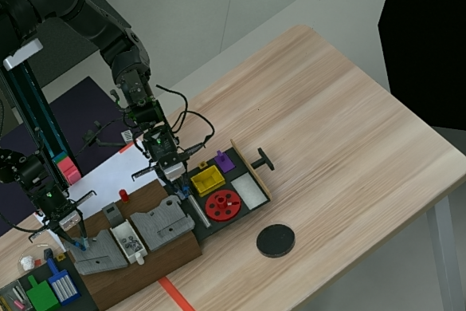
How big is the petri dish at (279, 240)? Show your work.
Real size ≈ 8.7 cm
Edge pixels: (255, 246), (294, 233)
Size in pixels = sqrt((294 - 255)^2 + (246 - 233)^2) = 41 px
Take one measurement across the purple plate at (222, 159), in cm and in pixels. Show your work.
Real size ≈ 5.1 cm
Edge pixels: (216, 151), (230, 170)
Size in pixels = sqrt((230 - 216)^2 + (170 - 151)^2) = 24 px
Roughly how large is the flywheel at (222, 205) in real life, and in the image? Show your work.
Real size ≈ 7.8 cm
Edge pixels: (205, 205), (241, 205)
Size in pixels = 241 - 205 = 36 px
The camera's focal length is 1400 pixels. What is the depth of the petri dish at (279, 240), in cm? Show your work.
Depth = focal length * real size / size in pixels = 1400 * 8.7 / 41 = 297.1 cm
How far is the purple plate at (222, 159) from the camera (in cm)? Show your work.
Depth = focal length * real size / size in pixels = 1400 * 5.1 / 24 = 297.5 cm
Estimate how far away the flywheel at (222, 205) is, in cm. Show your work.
Depth = focal length * real size / size in pixels = 1400 * 7.8 / 36 = 303.3 cm
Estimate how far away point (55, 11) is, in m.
2.89
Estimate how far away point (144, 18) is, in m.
4.49
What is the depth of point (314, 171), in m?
3.05
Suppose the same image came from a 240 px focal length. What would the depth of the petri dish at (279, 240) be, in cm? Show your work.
Depth = focal length * real size / size in pixels = 240 * 8.7 / 41 = 50.9 cm
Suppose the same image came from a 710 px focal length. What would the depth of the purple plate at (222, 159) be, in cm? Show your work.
Depth = focal length * real size / size in pixels = 710 * 5.1 / 24 = 150.9 cm
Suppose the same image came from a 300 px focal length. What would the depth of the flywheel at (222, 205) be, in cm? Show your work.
Depth = focal length * real size / size in pixels = 300 * 7.8 / 36 = 65.0 cm
